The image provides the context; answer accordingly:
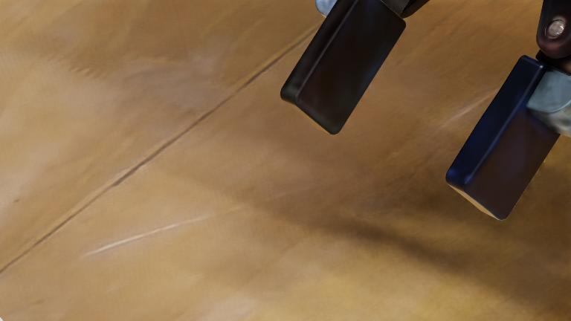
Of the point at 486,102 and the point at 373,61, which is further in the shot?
the point at 486,102

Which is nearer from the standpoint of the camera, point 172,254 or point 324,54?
point 324,54

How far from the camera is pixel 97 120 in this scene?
67.8 cm

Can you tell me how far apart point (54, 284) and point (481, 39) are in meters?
0.219

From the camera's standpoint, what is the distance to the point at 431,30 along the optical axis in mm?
750

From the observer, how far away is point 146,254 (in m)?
0.613

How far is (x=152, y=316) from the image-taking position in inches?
23.05

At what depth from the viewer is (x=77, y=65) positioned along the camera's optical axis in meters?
0.709

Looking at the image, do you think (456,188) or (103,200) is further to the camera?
(103,200)

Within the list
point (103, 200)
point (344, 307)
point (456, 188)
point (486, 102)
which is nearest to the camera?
point (456, 188)

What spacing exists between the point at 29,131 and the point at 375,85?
123 mm

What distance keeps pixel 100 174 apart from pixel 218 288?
7.1 centimetres

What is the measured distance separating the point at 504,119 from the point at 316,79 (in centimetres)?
6.5

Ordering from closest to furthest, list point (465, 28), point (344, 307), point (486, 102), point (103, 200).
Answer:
point (344, 307)
point (103, 200)
point (486, 102)
point (465, 28)

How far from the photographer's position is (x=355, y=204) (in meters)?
0.645

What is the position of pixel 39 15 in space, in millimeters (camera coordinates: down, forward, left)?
(-52, 738, 88)

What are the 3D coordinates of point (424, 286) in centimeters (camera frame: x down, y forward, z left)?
(3.7, 60.9, -4.1)

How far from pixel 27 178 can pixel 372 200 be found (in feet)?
0.355

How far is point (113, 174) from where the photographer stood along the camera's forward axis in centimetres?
65.0

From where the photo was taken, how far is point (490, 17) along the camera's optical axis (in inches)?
30.00

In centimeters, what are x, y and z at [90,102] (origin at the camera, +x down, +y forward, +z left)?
(-1.9, 68.8, 6.5)

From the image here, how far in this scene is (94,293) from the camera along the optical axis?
59.4 cm
